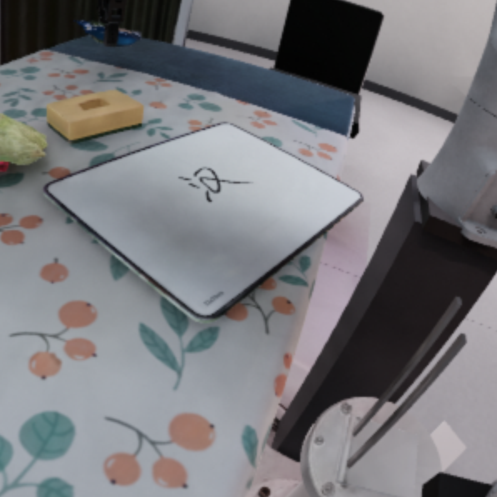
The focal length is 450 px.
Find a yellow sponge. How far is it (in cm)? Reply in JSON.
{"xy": [105, 115], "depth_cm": 52.1}
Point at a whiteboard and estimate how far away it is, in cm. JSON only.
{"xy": [251, 210], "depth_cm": 45.3}
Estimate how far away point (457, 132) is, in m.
0.483
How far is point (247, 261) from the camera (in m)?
0.391
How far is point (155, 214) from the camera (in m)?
0.422
